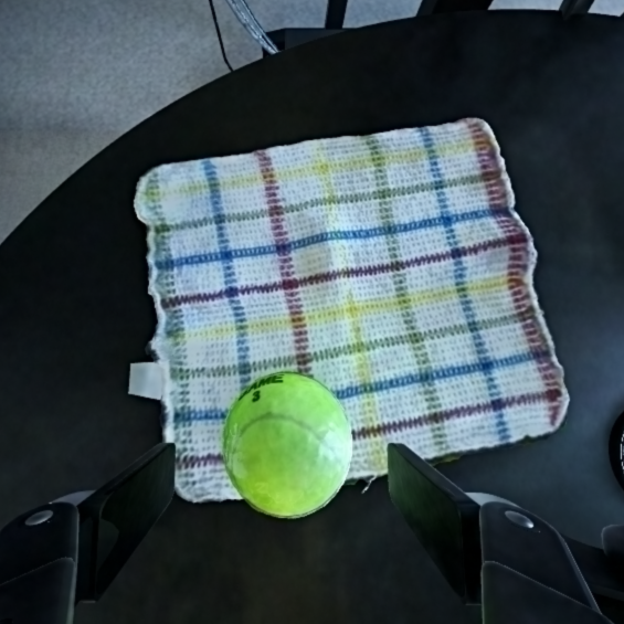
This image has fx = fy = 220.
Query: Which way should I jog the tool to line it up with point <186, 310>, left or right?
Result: Left.
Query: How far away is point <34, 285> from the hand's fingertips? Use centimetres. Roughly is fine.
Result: Approx. 22 cm.
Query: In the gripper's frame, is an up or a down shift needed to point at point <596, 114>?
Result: Up.
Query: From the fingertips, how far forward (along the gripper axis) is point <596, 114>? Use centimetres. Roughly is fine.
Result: Approx. 6 cm.
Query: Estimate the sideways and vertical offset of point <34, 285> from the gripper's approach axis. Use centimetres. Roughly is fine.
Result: Left: 19 cm, up: 10 cm.
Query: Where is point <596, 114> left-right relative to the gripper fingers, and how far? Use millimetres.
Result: Right: 265 mm.
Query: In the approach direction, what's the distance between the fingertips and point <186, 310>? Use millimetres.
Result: Approx. 51 mm.
